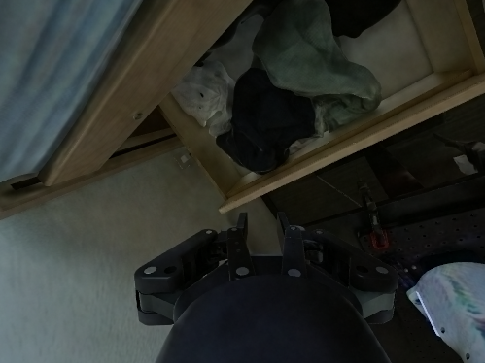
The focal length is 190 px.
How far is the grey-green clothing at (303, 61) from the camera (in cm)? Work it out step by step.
True size ≈ 28.7 cm
Opposite edges: (275, 7), (339, 128)
Size in the image = √((339 - 275)² + (128 - 7)²) = 137 px
Distance = focal length × true size / size in the image = 190 × 28.7 / 137 = 39.8 cm
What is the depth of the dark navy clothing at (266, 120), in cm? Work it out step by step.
True size ≈ 21.5 cm
Opposite edges: (239, 164), (286, 89)
Size in the image = √((286 - 239)² + (164 - 89)²) = 89 px
Distance = focal length × true size / size in the image = 190 × 21.5 / 89 = 45.9 cm
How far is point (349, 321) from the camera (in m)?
0.052
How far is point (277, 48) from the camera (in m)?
0.374
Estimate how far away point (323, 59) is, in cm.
37.4
